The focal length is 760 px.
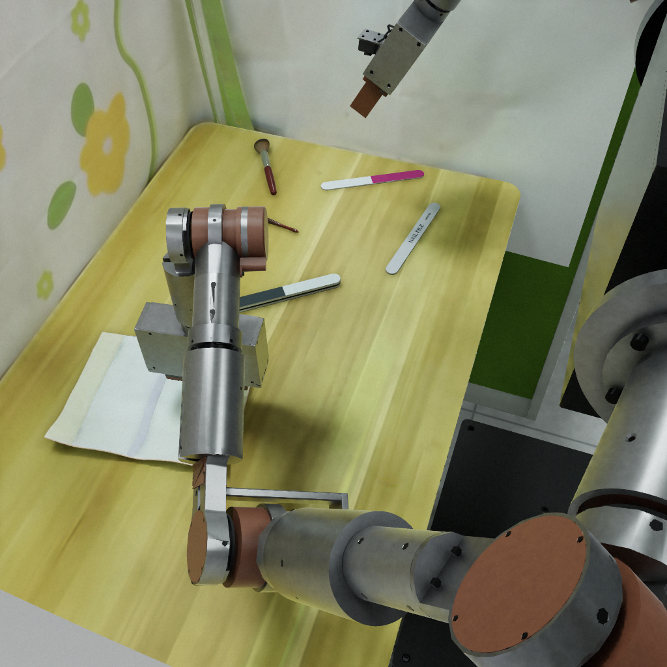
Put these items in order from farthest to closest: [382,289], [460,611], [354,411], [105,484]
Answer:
1. [382,289]
2. [354,411]
3. [105,484]
4. [460,611]

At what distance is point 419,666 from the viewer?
45.04 inches

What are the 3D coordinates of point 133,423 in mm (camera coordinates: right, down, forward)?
(-259, 116, 984)

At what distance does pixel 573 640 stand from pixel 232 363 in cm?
43.6

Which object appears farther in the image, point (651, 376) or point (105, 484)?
point (105, 484)

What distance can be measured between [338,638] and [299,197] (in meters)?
0.718

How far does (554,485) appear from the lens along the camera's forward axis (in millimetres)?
1332

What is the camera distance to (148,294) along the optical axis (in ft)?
3.721

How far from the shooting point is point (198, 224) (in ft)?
2.441

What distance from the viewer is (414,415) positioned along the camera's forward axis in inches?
39.22

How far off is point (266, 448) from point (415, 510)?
203 millimetres

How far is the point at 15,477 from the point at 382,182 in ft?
2.393

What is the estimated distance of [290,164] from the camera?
1322mm

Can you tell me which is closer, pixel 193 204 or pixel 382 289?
pixel 382 289

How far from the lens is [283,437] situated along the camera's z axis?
977mm

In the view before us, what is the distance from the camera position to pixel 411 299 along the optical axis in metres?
1.123

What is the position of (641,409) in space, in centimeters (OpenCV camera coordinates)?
(17.9, 4.4, 44.2)
